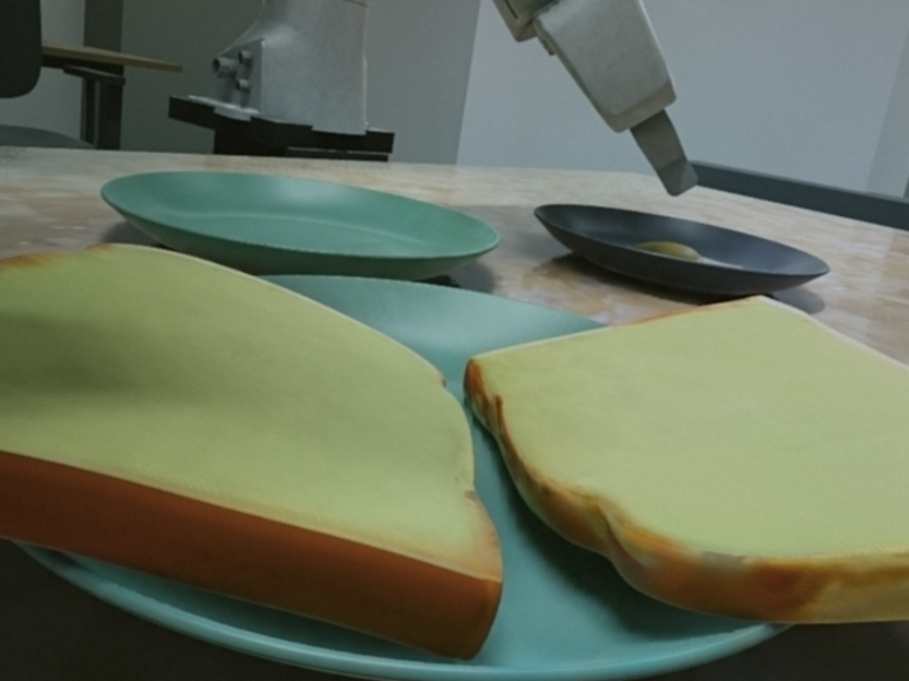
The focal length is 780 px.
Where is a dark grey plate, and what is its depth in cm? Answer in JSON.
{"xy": [600, 231], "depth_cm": 53.2}
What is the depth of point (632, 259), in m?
0.404
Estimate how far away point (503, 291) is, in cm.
35.9
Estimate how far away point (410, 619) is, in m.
0.097
